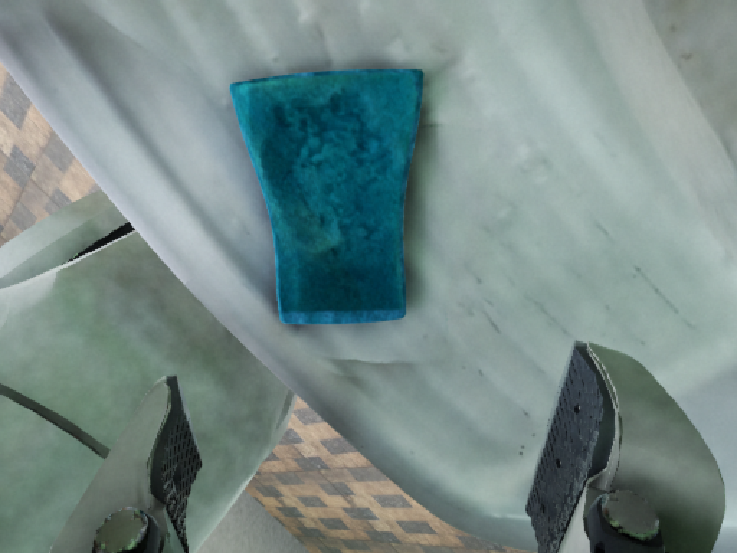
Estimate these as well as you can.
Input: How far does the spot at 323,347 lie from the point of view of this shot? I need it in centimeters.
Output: About 25.2 cm.
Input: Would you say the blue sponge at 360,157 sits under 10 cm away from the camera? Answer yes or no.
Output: No.
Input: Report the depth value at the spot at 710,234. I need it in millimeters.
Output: About 244 mm.
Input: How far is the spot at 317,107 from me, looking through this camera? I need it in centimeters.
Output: About 19.2 cm.
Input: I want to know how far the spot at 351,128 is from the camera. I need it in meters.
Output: About 0.196 m.
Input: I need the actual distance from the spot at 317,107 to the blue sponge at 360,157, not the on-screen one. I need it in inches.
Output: About 1.1 in.
